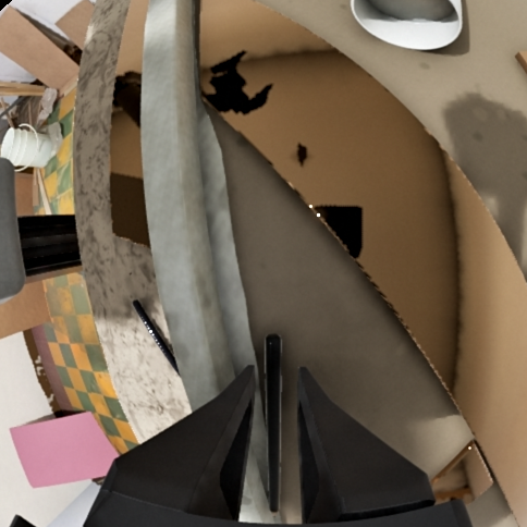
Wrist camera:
find the forward offset of the spot at (341, 289) from the fingertips along the tool axis
(in centimeters) Return JSON. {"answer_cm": 1.7}
Check whether the spot at (244, 148) lies right of the TCP. Return JSON. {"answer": false}
My fingers vs the spot at (341, 289): how far apart, left to right (centimeters)? Return JSON. Positive means right. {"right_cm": 2.7}
left or right for the spot at (463, 56)
Return JSON. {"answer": "right"}
